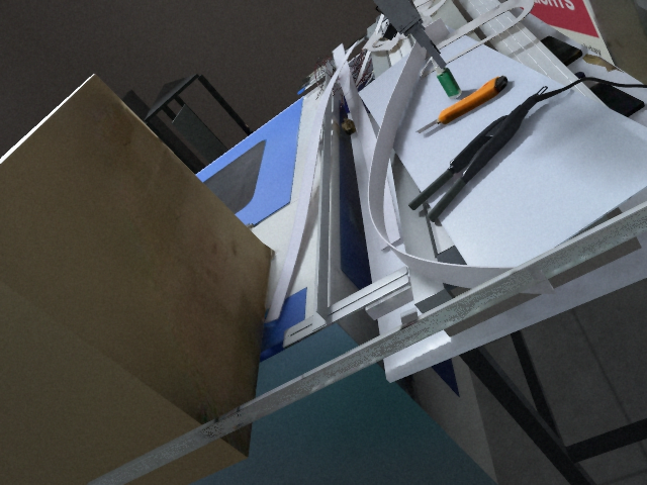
From where the picture was taken, the black rack near (174, 122) is about 308.0 centimeters away.
From where the picture was taken, the black heating iron near (499, 134) is about 93.6 centimeters away.
From where the picture was taken, the orange utility knife near (448, 113) is about 112.2 centimeters away.
From where the picture was taken, the black cord near (547, 94) is about 94.3 centimeters away.
